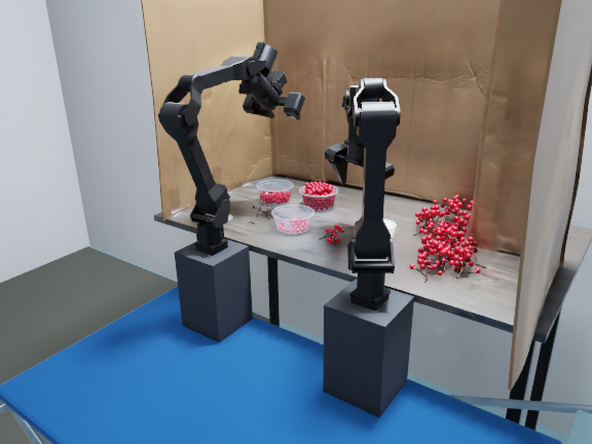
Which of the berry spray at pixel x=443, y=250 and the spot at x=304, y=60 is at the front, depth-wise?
berry spray at pixel x=443, y=250
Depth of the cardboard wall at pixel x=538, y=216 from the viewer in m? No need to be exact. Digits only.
0.8
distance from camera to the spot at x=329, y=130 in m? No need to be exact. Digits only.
1.8
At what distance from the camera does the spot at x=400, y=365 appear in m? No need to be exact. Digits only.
1.2
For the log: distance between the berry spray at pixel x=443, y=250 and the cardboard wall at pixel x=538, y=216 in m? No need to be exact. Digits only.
0.4
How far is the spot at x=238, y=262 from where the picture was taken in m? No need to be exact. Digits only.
1.4
